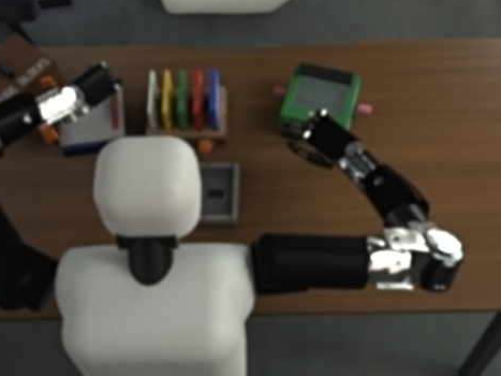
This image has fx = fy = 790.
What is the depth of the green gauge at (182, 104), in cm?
175.8
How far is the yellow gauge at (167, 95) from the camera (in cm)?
179.2
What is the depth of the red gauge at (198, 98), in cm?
175.8
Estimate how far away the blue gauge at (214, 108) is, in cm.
175.8
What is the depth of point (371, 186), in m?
1.427
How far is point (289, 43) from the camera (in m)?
2.900
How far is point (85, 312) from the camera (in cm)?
117.6
